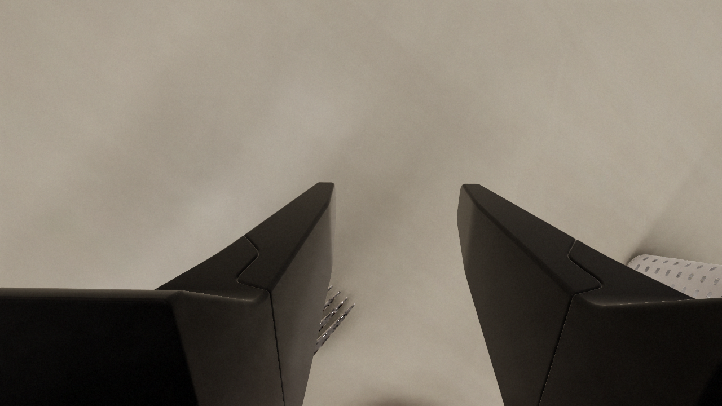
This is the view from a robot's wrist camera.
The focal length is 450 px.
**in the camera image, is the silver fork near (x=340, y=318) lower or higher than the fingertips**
Lower

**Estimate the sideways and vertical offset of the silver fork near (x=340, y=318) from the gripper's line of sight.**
Left 2.2 centimeters, down 12.8 centimeters

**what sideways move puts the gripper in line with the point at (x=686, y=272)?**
Right 18.8 centimeters

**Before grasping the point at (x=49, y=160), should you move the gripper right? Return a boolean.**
False

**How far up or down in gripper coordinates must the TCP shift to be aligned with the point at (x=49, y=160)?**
Down 3.6 centimeters

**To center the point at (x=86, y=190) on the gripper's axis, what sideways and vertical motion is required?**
Left 14.8 centimeters, down 5.1 centimeters

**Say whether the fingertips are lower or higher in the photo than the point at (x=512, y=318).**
Higher

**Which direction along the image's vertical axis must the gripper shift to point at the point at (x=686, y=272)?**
Down

